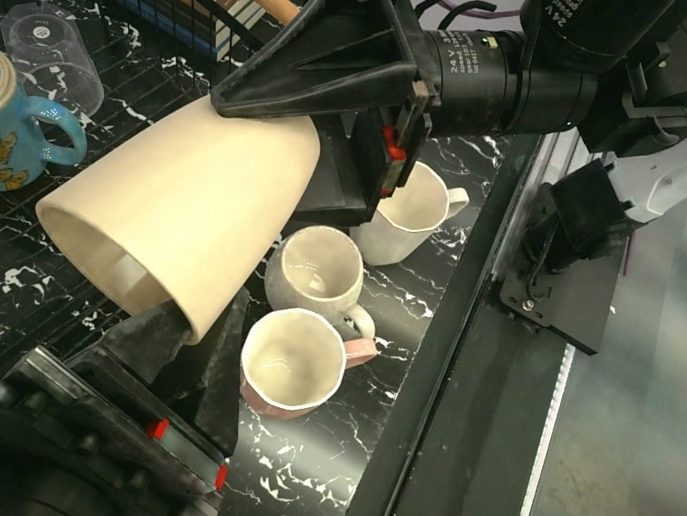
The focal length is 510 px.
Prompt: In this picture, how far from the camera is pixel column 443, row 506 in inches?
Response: 19.6 inches.

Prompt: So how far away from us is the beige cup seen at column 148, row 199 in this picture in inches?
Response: 6.8 inches.

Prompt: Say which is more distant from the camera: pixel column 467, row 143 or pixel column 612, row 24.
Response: Pixel column 467, row 143.

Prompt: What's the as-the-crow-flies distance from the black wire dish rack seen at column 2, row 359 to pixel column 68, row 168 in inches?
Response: 11.3 inches.

